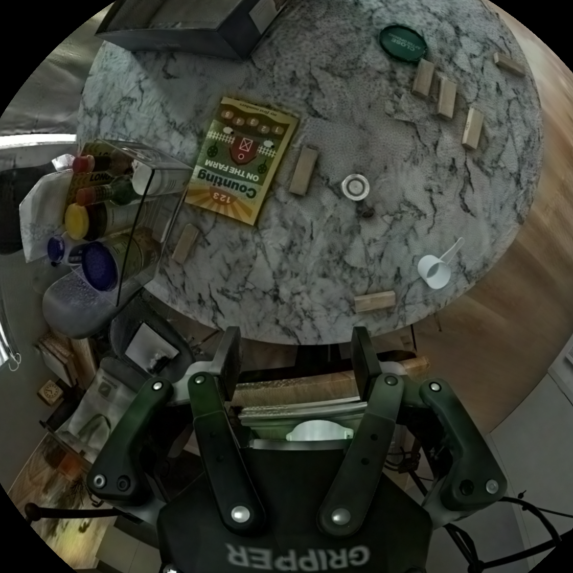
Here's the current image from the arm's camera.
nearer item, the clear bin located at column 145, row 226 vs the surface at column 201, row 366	The surface at column 201, row 366
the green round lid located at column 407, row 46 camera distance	0.230 meters
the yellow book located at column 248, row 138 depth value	0.337 meters
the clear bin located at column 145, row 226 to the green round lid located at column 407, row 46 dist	0.526 meters
